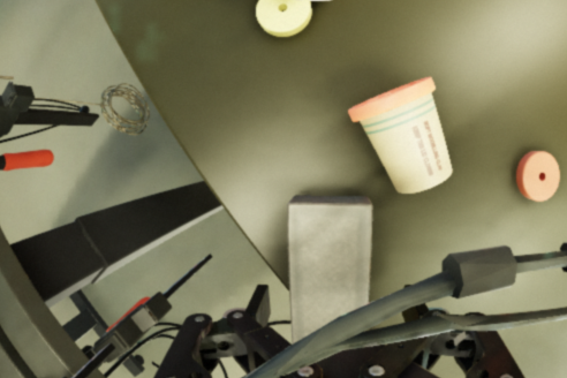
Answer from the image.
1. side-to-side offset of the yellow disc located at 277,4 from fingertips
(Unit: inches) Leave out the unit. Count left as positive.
1.5
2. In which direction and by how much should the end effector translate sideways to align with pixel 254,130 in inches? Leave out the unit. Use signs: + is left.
2.2
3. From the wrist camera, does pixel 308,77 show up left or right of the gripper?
left
